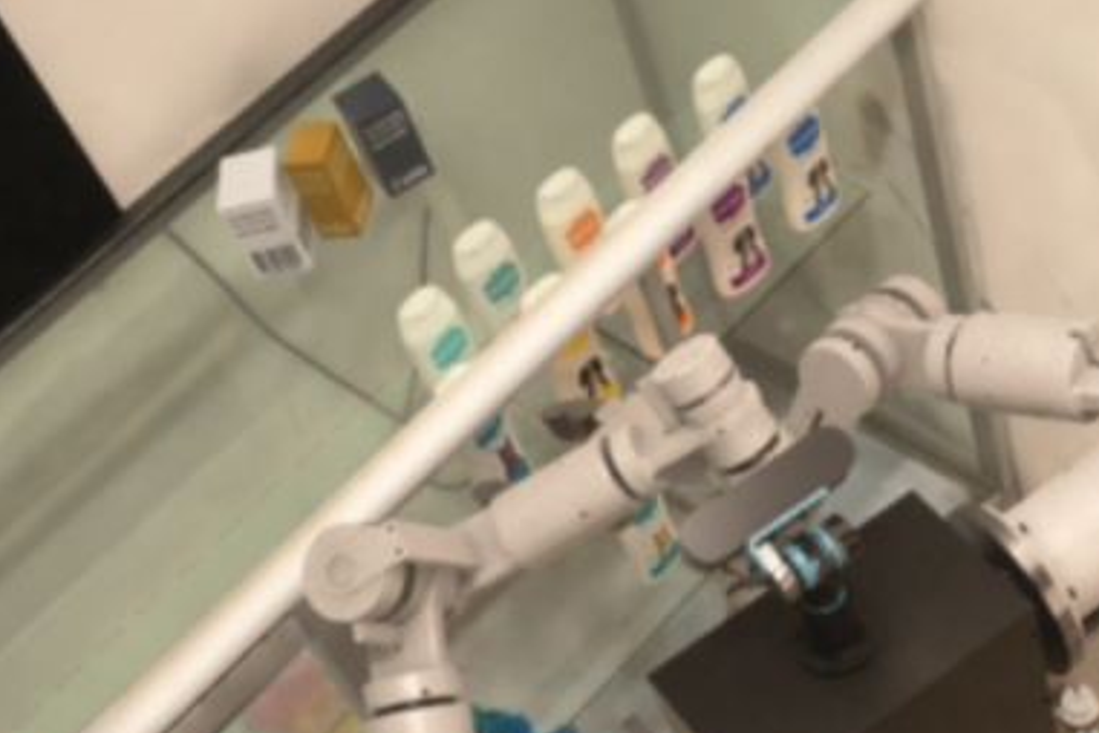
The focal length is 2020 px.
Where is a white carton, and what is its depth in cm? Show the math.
Location: (281, 220)
Opposite edges: (236, 156), (293, 276)
Size in pixels = √((293 − 236)² + (276 − 156)²) = 133 px
Real size ≈ 13.7 cm
Distance from the camera = focal length × real size / size in pixels = 2020 × 13.7 / 133 = 208.1 cm
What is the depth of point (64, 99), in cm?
214.4
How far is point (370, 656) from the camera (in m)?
1.772
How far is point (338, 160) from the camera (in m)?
2.113
